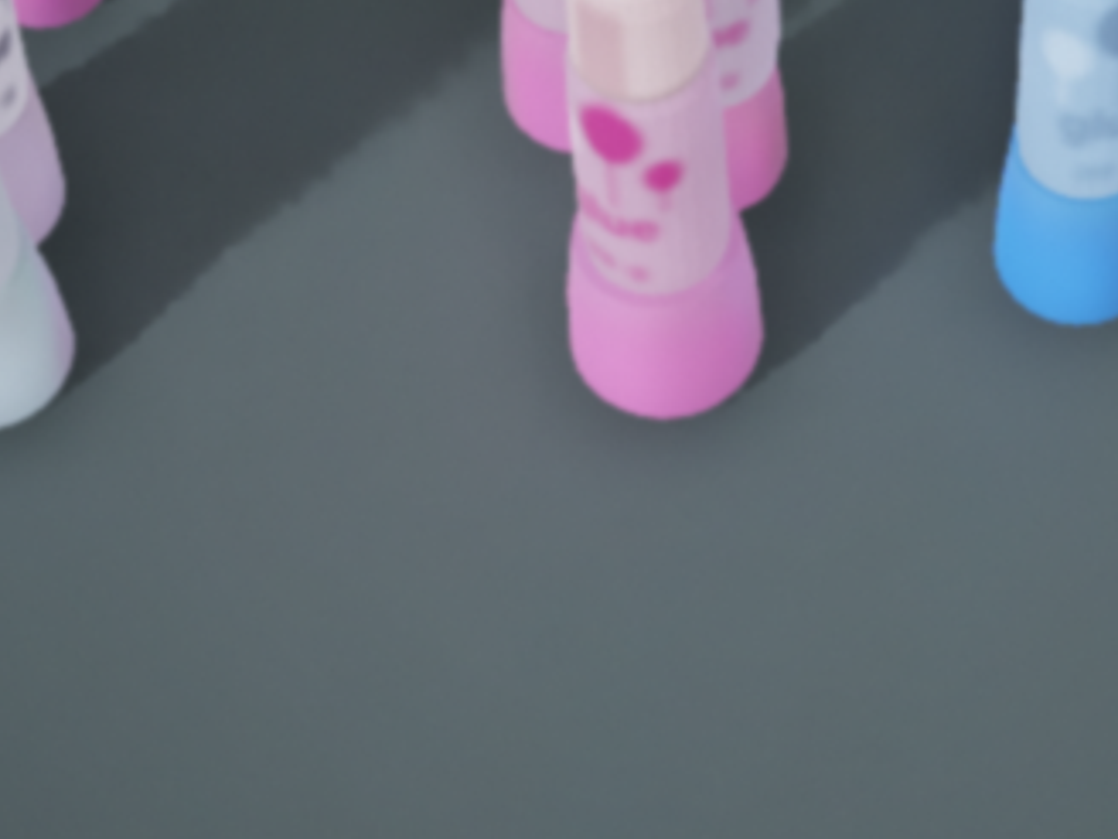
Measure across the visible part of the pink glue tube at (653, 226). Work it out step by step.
Actual size ≈ 1.7 cm
Opposite edges: (573, 234), (739, 218)
Size in pixels = sqrt((739 - 573)^2 + (234 - 218)^2) = 167 px
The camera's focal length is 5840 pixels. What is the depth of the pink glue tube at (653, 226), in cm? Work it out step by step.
Depth = focal length * actual size / size in pixels = 5840 * 1.7 / 167 = 59.4 cm
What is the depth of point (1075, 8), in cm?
58.5
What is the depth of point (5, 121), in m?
0.617
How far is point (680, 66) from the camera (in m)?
0.574
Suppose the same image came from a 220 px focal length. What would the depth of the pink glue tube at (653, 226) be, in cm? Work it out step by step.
Depth = focal length * actual size / size in pixels = 220 * 1.7 / 167 = 2.2 cm
